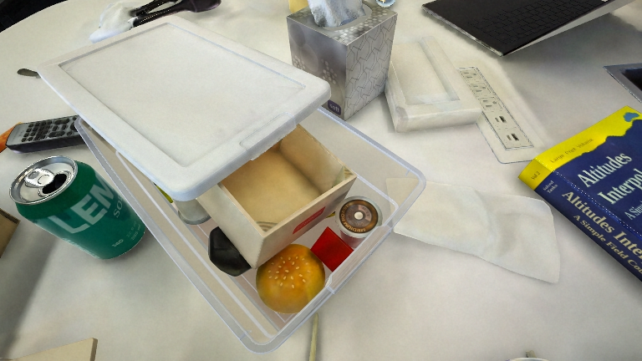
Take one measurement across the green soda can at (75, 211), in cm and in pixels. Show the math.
True size ≈ 7.3 cm
Opposite edges: (61, 238), (97, 172)
Size in pixels = √((97 − 61)² + (238 − 172)²) = 75 px
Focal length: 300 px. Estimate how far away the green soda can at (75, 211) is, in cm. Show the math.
Distance = focal length × true size ÷ size in pixels = 300 × 7.3 ÷ 75 = 29.2 cm
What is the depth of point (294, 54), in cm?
45.2
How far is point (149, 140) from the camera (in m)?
0.276
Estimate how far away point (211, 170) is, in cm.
24.9
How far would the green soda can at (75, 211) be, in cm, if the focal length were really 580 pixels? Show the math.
Distance = focal length × true size ÷ size in pixels = 580 × 7.3 ÷ 75 = 56.5 cm
